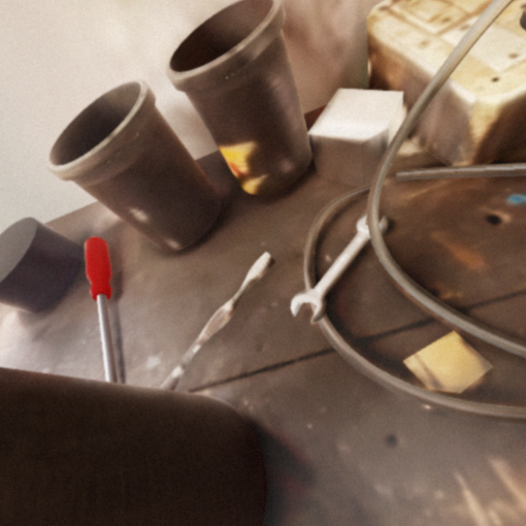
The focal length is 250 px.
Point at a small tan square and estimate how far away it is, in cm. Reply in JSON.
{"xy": [457, 360], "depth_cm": 14.7}
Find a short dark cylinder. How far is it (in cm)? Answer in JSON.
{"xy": [24, 271], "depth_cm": 29.8}
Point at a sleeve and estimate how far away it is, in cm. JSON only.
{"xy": [120, 159], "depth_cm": 19.8}
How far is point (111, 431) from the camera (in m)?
0.09
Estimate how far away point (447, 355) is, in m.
0.15
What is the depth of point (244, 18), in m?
0.21
